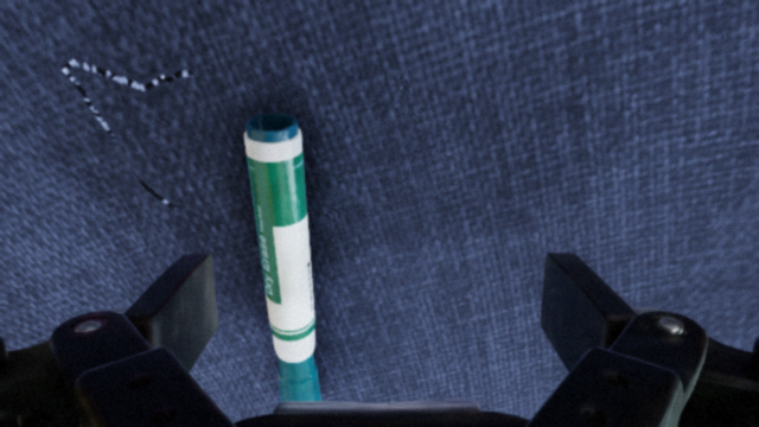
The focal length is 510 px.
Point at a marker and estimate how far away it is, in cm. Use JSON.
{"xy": [282, 150], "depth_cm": 15.2}
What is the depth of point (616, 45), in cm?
15.1
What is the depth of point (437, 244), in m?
0.19
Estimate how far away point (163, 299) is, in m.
0.10
